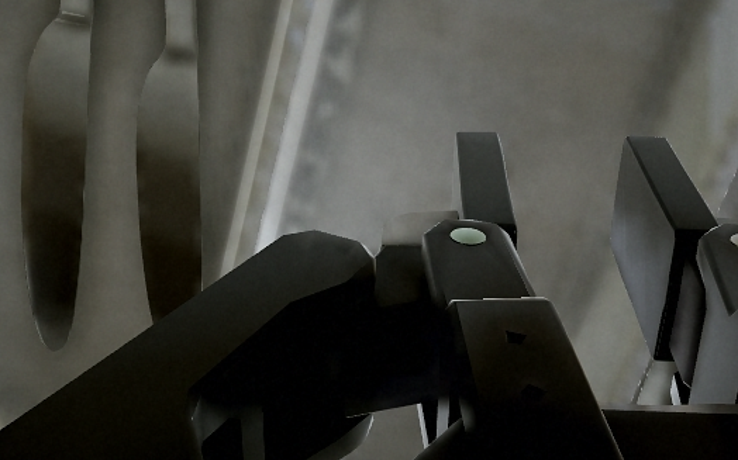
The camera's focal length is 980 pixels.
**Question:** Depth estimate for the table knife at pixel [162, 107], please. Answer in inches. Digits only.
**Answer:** 11.9

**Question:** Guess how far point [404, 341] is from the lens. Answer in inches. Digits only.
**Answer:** 4.9

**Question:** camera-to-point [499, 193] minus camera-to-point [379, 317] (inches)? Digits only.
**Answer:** 0.9

